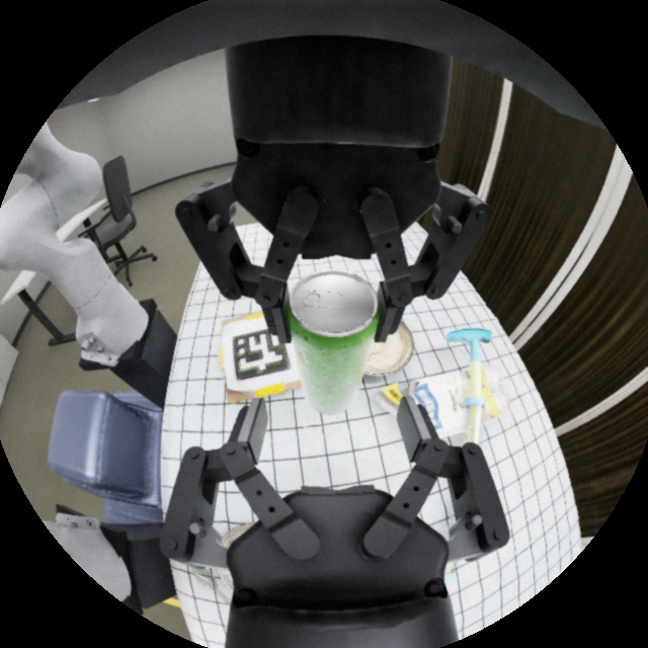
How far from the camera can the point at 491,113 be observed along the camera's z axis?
43.3cm

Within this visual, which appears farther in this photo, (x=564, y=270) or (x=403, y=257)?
(x=564, y=270)

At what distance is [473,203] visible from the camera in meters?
0.077

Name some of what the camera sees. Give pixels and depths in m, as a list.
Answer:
- green drink can (339, 358): 0.137 m

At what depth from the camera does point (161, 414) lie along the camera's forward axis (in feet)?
1.554

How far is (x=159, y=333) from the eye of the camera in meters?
0.469

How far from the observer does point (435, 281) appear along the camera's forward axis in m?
0.110

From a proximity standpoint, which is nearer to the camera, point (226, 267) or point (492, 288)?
point (226, 267)

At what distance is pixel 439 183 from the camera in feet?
0.241

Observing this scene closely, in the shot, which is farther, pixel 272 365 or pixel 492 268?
pixel 492 268

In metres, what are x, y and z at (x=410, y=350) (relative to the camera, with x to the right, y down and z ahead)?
(0.137, 0.043, 0.358)

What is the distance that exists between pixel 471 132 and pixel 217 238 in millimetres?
971

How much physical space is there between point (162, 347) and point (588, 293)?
1087 millimetres

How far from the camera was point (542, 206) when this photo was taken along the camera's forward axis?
0.407 metres

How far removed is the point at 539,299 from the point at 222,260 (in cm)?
76.2

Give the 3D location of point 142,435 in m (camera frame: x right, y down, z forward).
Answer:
(-0.418, 0.257, 0.390)

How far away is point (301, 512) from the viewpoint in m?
0.071
